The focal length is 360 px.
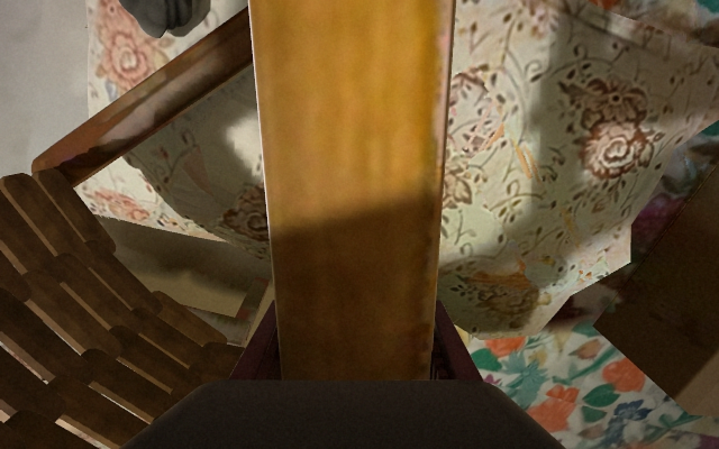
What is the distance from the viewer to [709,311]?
1.806 feet

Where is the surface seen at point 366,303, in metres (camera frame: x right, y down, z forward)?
(0.002, 0.018, 0.081)

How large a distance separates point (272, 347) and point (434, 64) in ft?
0.232

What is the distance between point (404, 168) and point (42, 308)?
0.330 meters

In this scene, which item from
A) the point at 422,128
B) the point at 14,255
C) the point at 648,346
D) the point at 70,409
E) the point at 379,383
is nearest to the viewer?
the point at 379,383

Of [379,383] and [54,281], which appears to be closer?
[379,383]

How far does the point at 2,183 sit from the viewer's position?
291mm

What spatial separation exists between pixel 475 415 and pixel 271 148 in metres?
0.061

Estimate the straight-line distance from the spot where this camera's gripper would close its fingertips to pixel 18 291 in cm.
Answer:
28.4

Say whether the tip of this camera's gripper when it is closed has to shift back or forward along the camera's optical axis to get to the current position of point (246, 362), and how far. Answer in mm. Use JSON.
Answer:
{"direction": "back", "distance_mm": 29}

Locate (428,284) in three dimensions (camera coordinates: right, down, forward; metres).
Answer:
(0.015, 0.013, 0.079)

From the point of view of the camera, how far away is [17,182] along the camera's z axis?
0.291 metres

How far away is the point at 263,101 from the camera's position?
68 millimetres

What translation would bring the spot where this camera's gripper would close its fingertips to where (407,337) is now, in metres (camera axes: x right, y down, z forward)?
(0.012, -0.007, -0.026)

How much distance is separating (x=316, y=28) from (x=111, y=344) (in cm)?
32.7

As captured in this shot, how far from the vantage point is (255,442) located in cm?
1.7

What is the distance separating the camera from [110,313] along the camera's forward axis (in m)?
0.311

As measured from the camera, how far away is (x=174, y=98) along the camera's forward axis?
1.025 feet

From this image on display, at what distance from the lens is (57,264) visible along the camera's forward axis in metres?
0.292

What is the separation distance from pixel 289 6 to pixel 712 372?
73.0cm

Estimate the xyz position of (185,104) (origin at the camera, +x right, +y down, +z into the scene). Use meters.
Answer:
(-0.150, -0.103, 0.314)

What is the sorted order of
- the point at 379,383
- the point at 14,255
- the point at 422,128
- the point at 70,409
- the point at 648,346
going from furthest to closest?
1. the point at 648,346
2. the point at 14,255
3. the point at 70,409
4. the point at 422,128
5. the point at 379,383

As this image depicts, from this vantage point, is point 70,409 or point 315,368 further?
point 70,409

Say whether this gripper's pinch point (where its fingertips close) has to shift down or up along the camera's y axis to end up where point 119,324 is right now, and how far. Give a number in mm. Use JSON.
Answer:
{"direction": "down", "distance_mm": 54}

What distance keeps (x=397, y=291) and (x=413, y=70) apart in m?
0.045

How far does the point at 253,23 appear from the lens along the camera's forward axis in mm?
64

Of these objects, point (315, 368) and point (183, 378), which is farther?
point (183, 378)
